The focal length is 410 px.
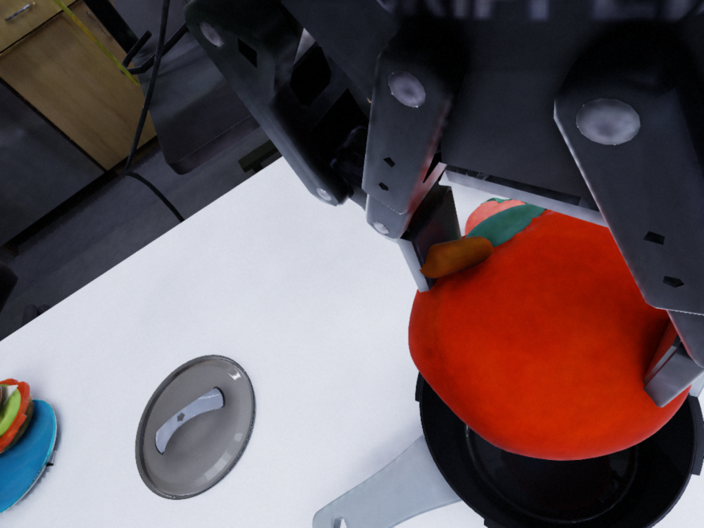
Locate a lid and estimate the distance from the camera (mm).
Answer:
(190, 409), 329 mm

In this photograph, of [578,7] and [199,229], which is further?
[199,229]

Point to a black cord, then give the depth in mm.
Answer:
(141, 42), 711 mm

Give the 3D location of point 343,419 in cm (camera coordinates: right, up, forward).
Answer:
(-0.6, -11.5, 30.6)

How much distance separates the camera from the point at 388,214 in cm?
10.2

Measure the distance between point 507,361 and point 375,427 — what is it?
210 mm

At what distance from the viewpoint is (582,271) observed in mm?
107

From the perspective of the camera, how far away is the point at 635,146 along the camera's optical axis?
0.043 m

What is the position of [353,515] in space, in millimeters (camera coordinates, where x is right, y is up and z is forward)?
(1, -123, 202)

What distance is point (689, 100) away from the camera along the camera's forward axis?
39mm

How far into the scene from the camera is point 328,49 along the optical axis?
2.85 inches

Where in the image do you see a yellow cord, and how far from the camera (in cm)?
(130, 76), 64.5 cm

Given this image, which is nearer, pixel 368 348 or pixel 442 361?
pixel 442 361

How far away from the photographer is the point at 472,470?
10.00 inches

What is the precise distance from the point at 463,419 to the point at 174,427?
0.911 feet

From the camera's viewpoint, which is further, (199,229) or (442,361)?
(199,229)

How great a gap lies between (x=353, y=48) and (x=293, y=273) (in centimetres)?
33.5

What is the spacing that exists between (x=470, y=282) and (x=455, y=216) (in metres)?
0.022

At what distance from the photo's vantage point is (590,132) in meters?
0.044

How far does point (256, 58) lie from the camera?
83mm
